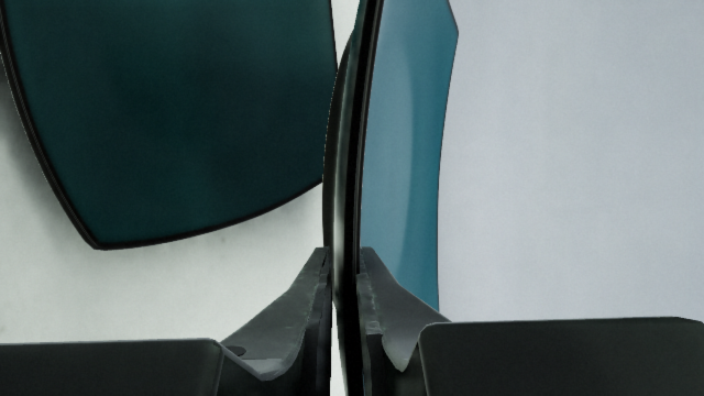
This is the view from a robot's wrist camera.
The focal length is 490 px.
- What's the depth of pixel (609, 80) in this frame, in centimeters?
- It's about 38 centimeters away.
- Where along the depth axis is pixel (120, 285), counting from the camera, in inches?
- Estimated at 9 inches.
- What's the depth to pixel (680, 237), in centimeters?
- The depth is 38 centimeters.
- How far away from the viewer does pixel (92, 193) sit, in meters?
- 0.20 meters.
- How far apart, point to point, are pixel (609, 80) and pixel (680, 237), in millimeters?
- Approximately 133 millimeters.
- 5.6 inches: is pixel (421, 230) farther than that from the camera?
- Yes.
